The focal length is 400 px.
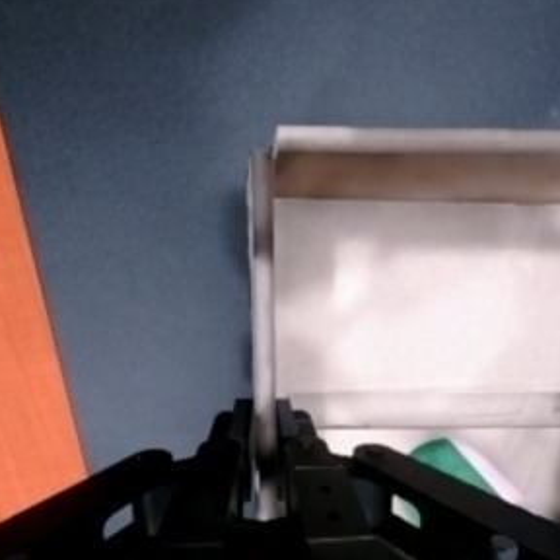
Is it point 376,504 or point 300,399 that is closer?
point 376,504

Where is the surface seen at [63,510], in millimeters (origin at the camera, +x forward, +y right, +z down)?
(77, -46, 50)

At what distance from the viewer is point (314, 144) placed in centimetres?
10.7

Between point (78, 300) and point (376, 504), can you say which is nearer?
point (376, 504)

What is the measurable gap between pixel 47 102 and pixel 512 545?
0.757 ft

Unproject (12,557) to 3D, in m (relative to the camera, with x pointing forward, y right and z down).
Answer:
(0.063, -0.048, 0.051)

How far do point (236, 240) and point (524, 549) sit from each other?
0.167 metres

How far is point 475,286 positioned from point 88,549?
0.626 feet

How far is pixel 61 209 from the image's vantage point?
0.201m

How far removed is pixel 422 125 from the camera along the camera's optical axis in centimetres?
20.4

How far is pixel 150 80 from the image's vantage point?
0.199 meters

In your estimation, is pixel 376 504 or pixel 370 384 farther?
pixel 370 384

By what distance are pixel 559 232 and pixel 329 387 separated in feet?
0.430

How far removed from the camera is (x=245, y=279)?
0.206 meters

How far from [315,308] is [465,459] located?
10.2cm

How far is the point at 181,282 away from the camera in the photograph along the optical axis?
20.5 cm

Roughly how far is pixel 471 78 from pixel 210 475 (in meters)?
0.203

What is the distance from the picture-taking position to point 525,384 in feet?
0.660

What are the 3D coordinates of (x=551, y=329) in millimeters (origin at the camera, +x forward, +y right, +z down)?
(202, 137, 30)

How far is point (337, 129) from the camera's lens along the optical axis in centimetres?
10.7

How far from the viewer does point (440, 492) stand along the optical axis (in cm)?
8.2
